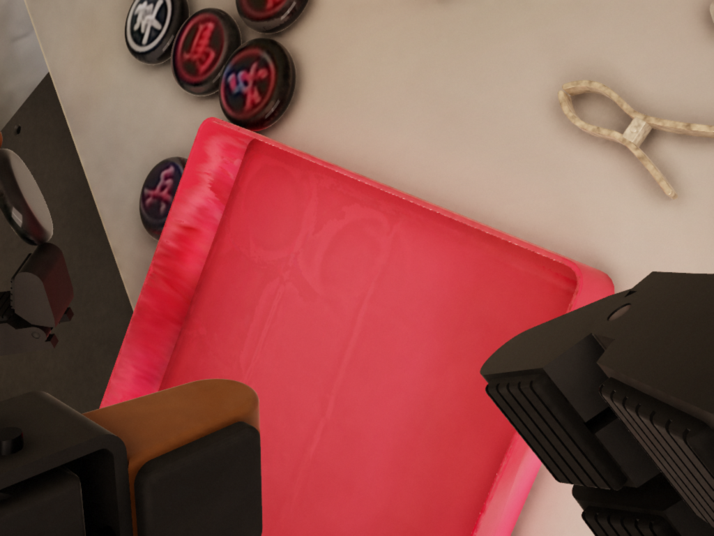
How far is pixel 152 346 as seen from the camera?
0.391 m

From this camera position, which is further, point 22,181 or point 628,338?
point 22,181

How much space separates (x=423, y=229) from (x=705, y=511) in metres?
0.238

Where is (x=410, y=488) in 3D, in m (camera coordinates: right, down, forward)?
(0.021, 0.087, 0.314)

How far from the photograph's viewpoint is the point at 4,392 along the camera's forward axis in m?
0.591

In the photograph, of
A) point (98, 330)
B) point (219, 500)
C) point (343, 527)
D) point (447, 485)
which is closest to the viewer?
point (219, 500)

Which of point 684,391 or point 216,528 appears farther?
point 216,528

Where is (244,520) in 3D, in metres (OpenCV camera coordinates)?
(-0.018, 0.040, 0.125)

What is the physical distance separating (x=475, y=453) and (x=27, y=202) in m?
0.214

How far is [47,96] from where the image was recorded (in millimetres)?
604

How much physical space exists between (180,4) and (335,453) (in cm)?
24.8

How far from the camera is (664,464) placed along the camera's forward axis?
9.3 centimetres

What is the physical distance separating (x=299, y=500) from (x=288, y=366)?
58 mm

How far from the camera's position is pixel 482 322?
0.999ft

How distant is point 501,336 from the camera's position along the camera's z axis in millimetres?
299

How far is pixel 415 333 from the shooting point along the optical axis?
0.321 metres

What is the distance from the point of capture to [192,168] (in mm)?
368
